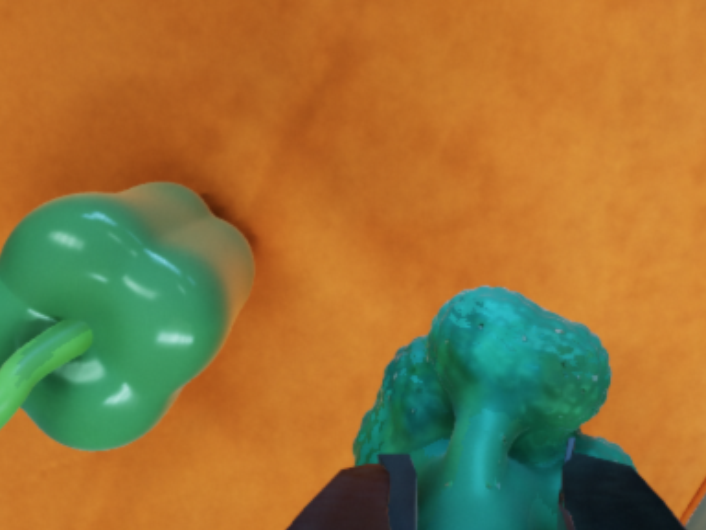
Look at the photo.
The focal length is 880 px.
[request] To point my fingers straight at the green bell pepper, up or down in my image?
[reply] Up
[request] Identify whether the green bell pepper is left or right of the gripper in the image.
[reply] Left
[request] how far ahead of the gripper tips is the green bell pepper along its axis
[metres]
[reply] Approx. 0.035 meters
